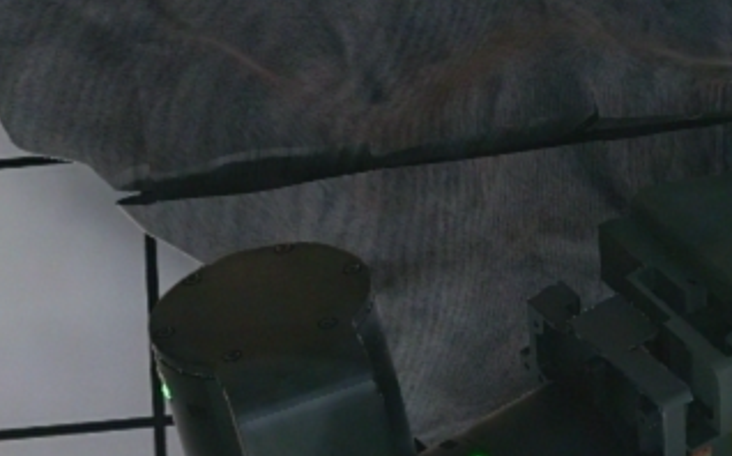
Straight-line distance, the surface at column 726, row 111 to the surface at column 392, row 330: 12.4 cm.
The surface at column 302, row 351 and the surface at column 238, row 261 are 5.3 cm apart.
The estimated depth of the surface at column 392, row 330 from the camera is 112.0 cm.
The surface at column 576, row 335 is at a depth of 96.2 cm.
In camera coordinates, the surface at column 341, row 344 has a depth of 88.9 cm.
